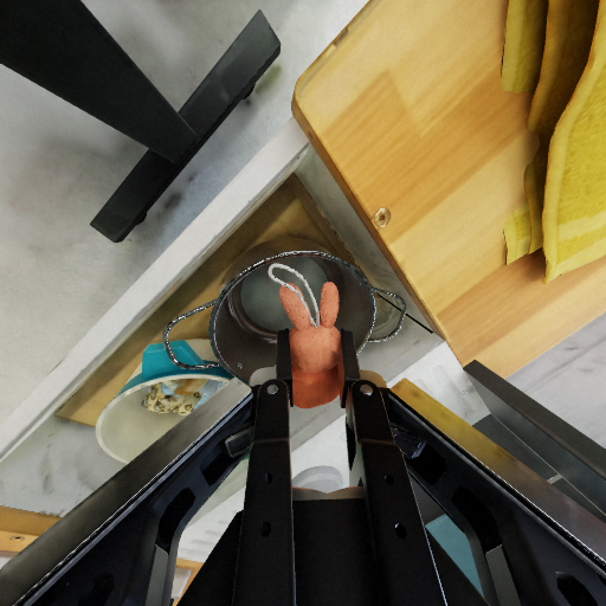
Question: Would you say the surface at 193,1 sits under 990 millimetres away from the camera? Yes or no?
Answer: Yes.

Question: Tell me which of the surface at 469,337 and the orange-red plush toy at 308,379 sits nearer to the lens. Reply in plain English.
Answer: Depth-wise, of the surface at 469,337 and the orange-red plush toy at 308,379, the nearer is the orange-red plush toy at 308,379.

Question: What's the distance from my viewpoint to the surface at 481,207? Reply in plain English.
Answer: The estimated depth of the surface at 481,207 from the camera is 108 millimetres.

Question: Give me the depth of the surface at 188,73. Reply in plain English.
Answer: The camera sees the surface at 188,73 at a depth of 469 millimetres.

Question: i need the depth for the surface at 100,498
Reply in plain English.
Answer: Seen from the camera, the surface at 100,498 lies at a depth of 50 millimetres.

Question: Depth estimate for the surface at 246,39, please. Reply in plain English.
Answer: In camera coordinates, the surface at 246,39 has a depth of 389 millimetres.

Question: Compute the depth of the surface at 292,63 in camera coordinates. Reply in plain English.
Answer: In this image, the depth of the surface at 292,63 is roughly 492 millimetres.

